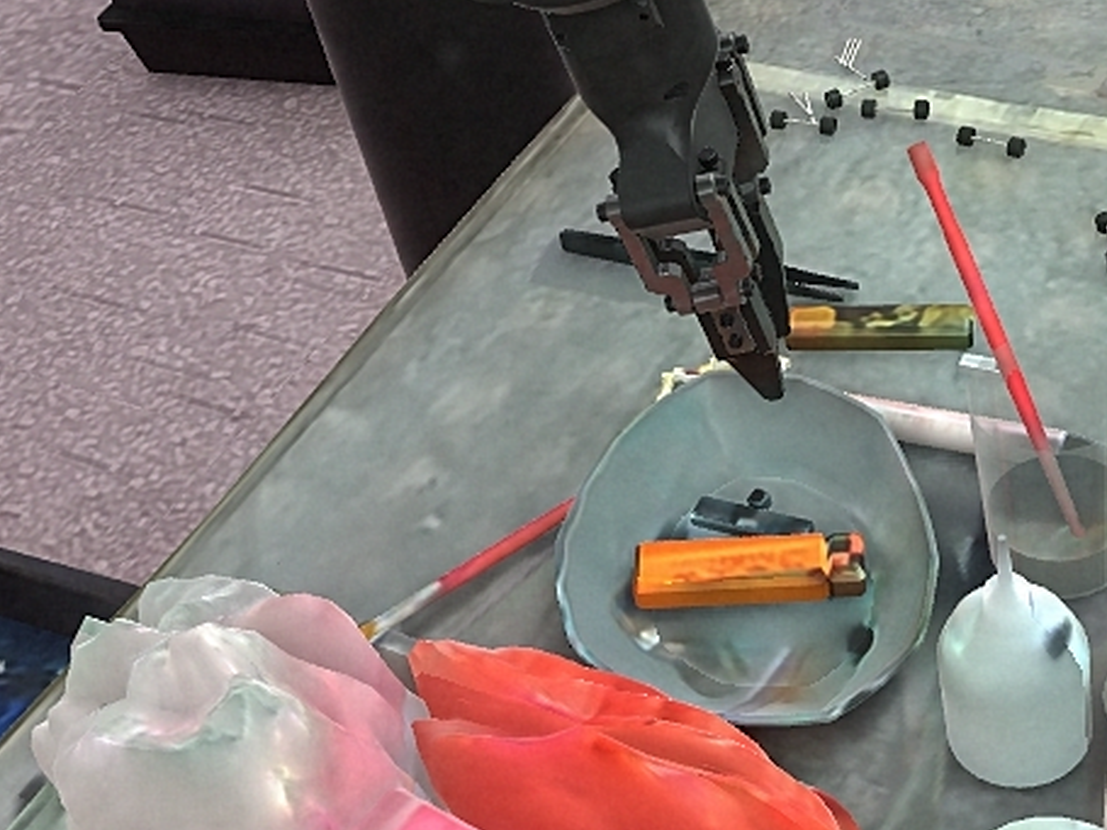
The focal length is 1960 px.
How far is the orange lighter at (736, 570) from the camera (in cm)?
69.0
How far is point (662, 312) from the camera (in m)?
0.824
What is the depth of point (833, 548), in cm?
69.5
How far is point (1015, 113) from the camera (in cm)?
87.1
